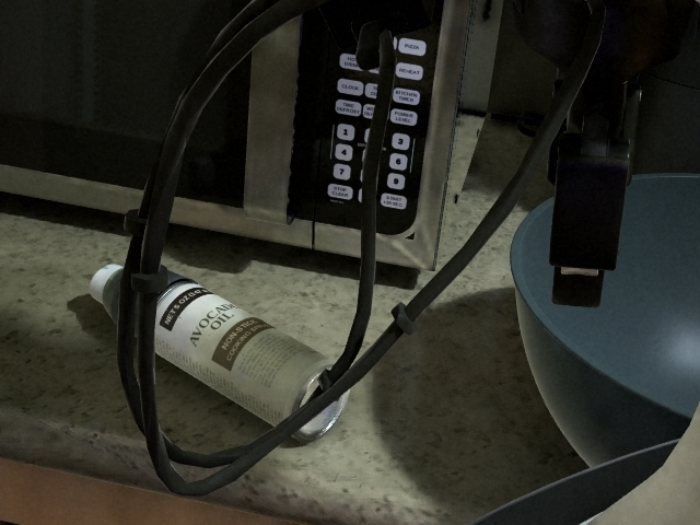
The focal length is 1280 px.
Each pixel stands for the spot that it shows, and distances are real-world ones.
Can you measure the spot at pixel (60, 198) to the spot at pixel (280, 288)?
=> Roughly 7.1 in
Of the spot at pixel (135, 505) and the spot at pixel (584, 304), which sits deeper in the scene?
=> The spot at pixel (135, 505)
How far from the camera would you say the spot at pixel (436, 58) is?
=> Roughly 32.7 in
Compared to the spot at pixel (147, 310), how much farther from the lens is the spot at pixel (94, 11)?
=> Roughly 19.9 in
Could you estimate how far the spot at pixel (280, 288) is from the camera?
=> Roughly 36.1 in
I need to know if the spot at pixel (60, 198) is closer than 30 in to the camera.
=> No
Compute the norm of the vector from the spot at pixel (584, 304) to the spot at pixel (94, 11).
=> Roughly 17.7 in
